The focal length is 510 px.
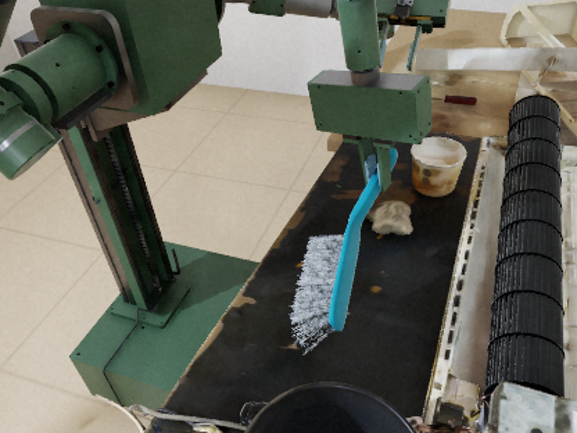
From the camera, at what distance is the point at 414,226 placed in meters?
0.991

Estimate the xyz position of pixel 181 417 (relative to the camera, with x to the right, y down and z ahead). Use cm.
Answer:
(-14.9, 27.8, 69.6)

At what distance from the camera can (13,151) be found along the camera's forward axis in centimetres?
67.6

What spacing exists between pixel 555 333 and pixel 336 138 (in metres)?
0.805

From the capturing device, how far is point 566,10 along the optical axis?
1.683 meters

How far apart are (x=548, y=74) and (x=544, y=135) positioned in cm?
75.3

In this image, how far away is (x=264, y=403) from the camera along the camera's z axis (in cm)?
70.0

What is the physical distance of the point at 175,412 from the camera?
2.329 ft

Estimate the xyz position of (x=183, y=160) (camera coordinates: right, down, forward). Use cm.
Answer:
(-52.9, -28.0, 262.2)

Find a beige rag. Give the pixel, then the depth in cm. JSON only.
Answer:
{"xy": [390, 215], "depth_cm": 98.4}

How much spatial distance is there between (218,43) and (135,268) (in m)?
0.624

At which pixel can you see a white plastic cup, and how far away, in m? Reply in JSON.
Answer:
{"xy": [432, 157], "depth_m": 1.111}

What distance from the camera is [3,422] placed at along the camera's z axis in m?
1.539

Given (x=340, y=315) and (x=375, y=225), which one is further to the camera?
(x=375, y=225)

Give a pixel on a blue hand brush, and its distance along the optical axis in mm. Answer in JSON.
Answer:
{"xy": [340, 262], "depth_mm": 649}

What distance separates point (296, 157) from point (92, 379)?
148.2cm

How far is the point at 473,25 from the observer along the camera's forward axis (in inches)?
73.30

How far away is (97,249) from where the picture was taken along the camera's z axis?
7.006 feet

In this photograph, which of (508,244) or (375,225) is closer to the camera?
(508,244)
